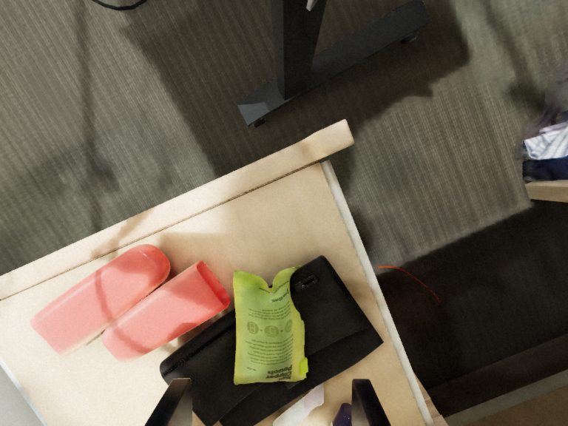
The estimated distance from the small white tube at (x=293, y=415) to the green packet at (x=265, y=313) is 11.2 centimetres.
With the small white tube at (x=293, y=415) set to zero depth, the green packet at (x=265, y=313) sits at -3.7 centimetres.
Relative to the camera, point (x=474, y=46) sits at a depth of 81.4 centimetres.
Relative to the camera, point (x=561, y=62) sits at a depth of 81.6 centimetres.
